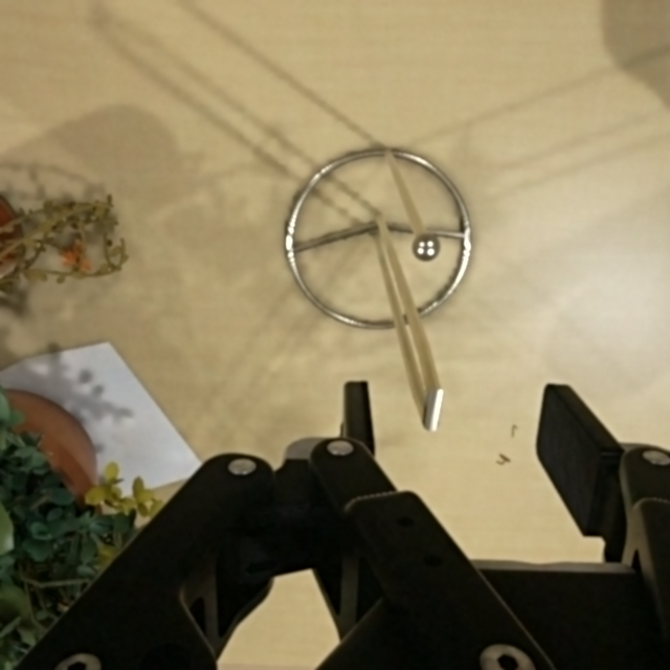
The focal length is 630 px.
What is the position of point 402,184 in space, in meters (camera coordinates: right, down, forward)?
(0.033, -0.075, 0.313)

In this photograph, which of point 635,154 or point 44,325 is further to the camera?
point 44,325

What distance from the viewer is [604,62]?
410 millimetres

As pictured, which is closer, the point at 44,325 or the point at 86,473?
the point at 86,473

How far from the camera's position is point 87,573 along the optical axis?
0.367m

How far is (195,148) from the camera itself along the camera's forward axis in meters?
0.436

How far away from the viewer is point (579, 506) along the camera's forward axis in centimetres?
14.0

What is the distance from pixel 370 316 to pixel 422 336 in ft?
0.849

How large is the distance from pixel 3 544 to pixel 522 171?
0.379 meters

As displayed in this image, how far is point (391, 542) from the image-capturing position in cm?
8.9

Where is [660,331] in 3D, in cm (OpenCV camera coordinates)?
(24.9, -0.3, 48.3)

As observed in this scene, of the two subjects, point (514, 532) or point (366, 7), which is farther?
point (514, 532)

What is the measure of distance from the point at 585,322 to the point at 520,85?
182 mm

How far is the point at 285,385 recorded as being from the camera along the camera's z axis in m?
0.507

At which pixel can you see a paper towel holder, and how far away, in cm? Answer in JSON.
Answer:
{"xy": [430, 416], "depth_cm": 19.7}

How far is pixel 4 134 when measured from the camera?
1.424ft

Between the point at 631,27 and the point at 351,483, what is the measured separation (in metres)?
0.411

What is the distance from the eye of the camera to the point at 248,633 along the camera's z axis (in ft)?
2.015
